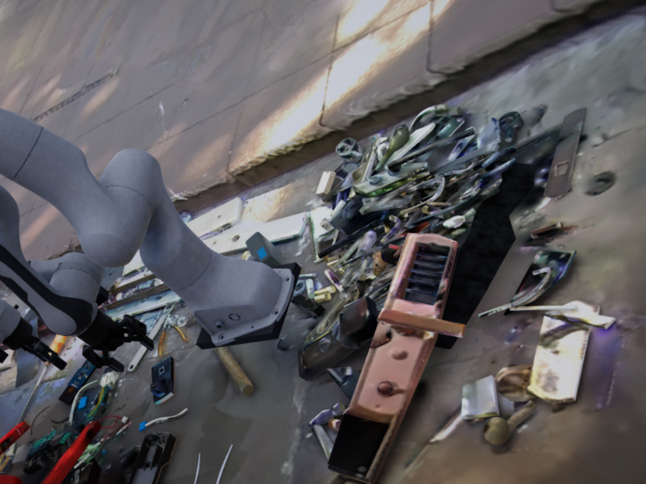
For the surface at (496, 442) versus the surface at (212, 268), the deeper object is the surface at (212, 268).
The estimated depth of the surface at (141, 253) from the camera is 1.82 m.
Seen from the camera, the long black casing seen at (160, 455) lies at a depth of 2.01 m.
